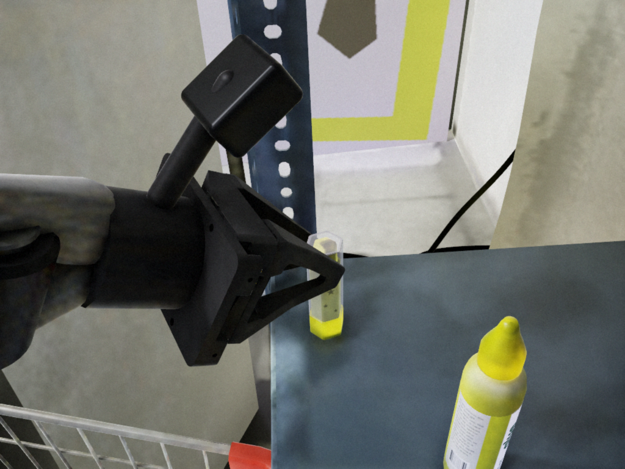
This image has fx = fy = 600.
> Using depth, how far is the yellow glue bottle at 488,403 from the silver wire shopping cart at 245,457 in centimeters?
around 24 cm
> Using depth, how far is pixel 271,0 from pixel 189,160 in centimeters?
around 166 cm
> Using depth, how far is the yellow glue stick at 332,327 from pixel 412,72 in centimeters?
around 176 cm
